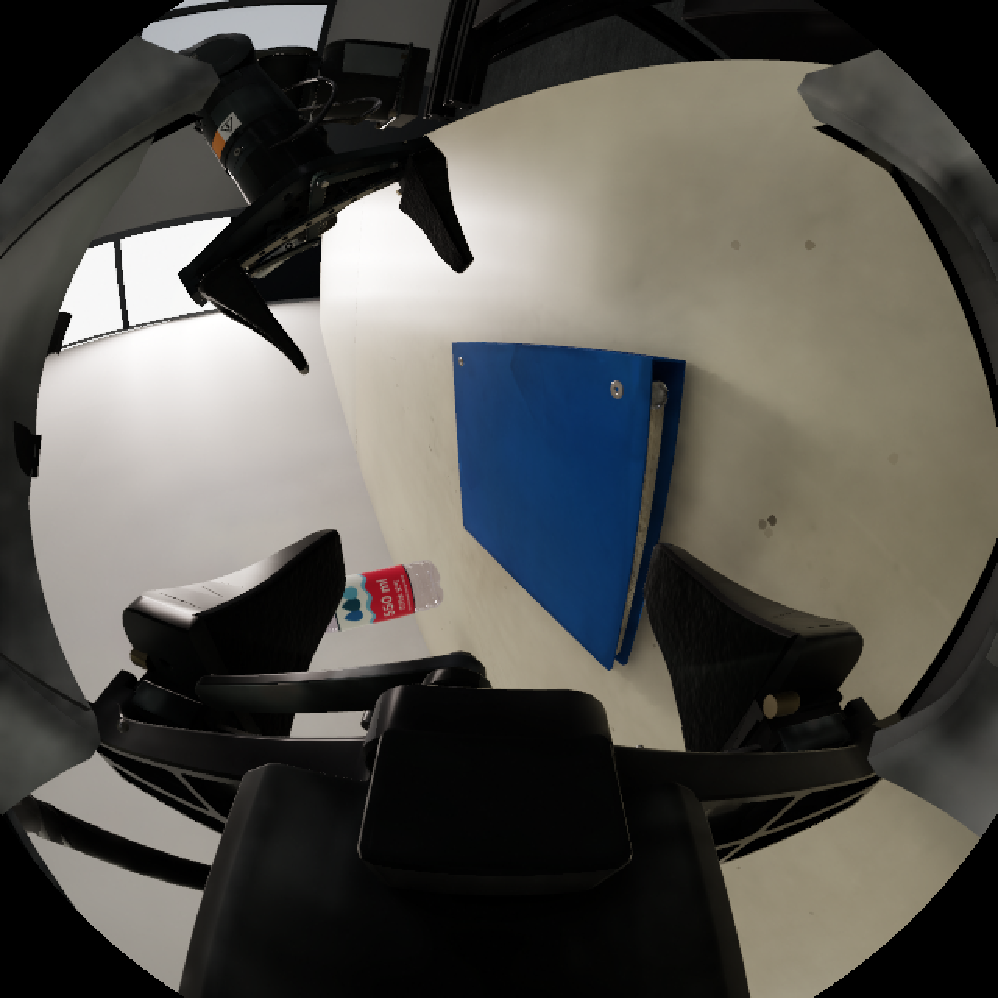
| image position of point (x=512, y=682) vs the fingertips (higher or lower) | lower |
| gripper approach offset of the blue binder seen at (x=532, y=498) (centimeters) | 10 |
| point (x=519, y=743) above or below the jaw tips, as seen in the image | below |
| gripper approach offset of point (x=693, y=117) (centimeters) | 4 |
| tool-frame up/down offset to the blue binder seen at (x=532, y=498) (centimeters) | down by 2 |
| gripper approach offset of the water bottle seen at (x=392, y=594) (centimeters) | 25 |
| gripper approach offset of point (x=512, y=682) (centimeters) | 14 |
